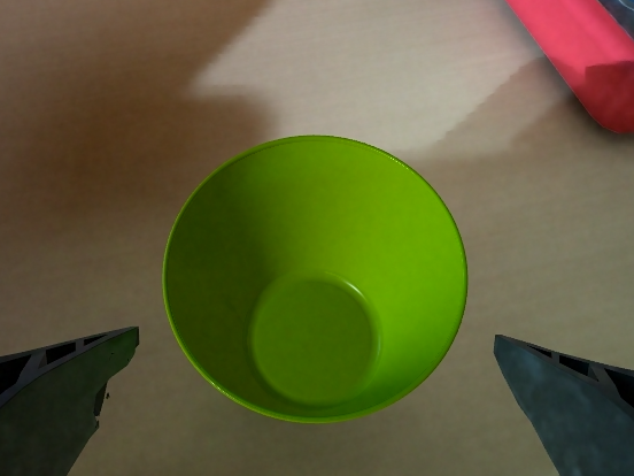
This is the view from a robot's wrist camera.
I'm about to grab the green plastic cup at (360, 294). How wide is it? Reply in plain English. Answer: 7.9 cm, roughly.
